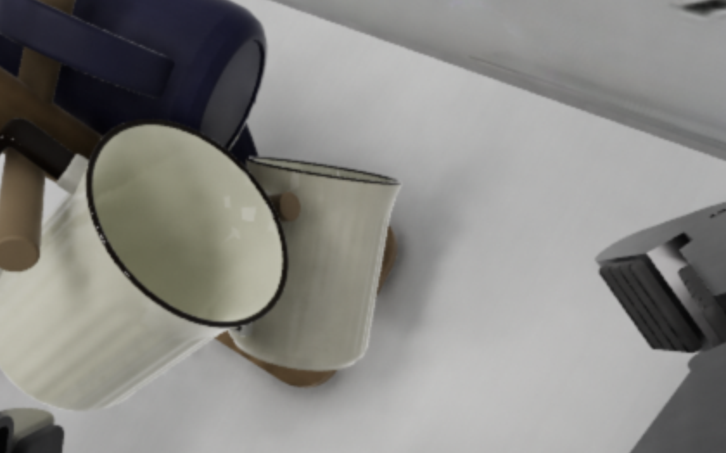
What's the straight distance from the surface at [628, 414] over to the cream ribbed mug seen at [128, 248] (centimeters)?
~27.2cm.

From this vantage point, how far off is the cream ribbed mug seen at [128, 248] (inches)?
~11.1in.

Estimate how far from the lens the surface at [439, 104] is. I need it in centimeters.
~45.3cm.

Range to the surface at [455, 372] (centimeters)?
~39.2cm.

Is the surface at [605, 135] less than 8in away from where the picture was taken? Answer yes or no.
No.

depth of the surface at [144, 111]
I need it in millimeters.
~238mm.

